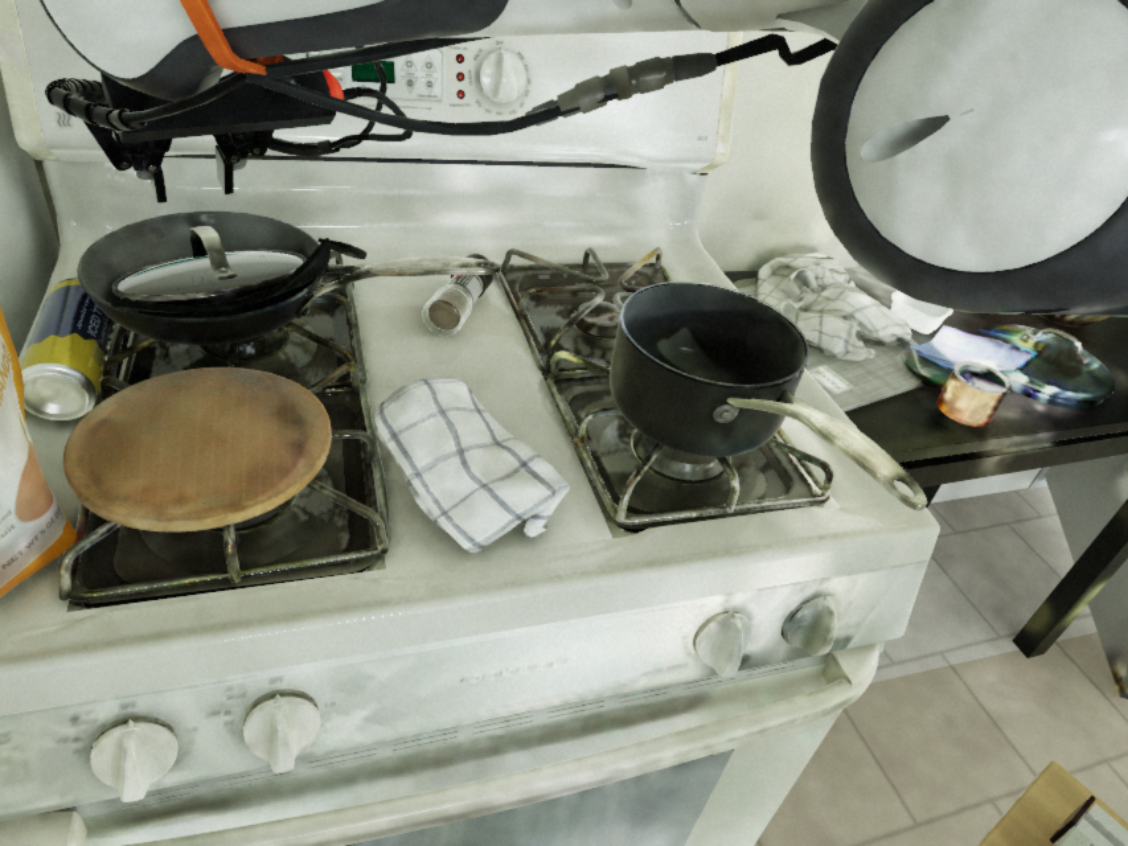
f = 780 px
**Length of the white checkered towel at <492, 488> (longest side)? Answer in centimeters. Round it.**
16

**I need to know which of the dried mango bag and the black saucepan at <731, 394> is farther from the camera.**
black saucepan

